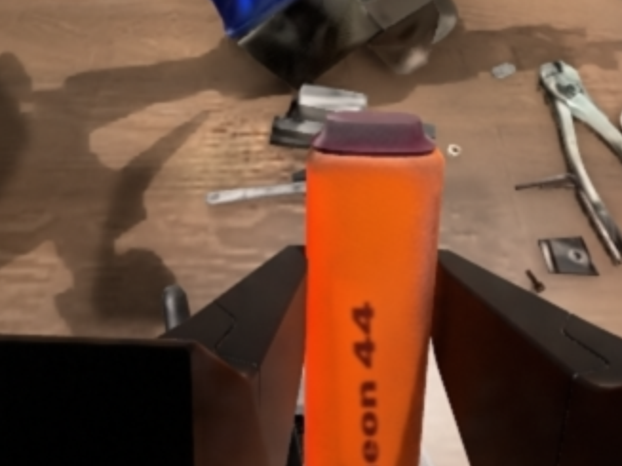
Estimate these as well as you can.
**Can you tell how far the point at [514, 143] is from the camera in millimetres? Leave out the unit.**
307

**Checking: how far is the small square metal plate at [562, 253] from my camera right now in millimetres? Leave out the unit.**
274

**i need the depth for the orange highlighter at [368, 168]
Report lengths in millimetres. Leave out the unit.**
88

**Range to the point at [381, 219] in millimetres? Leave out the unit.**
92

